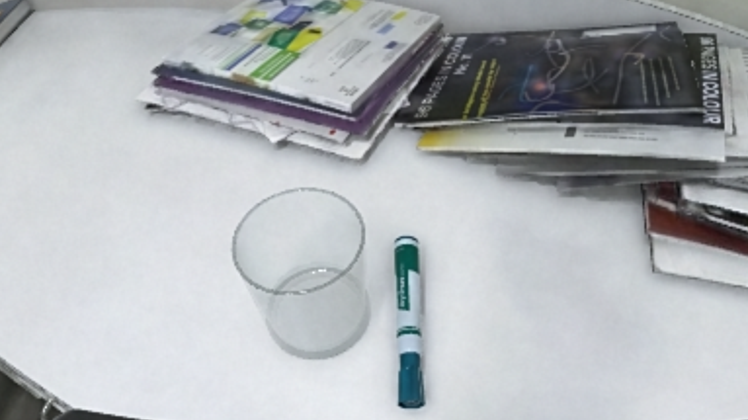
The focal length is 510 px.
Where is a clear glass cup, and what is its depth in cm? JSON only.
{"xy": [327, 307], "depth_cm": 29.2}
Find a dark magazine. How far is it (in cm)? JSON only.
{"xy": [653, 61], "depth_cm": 43.8}
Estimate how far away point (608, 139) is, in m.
0.40
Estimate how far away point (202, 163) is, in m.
0.46
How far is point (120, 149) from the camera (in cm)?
47.9
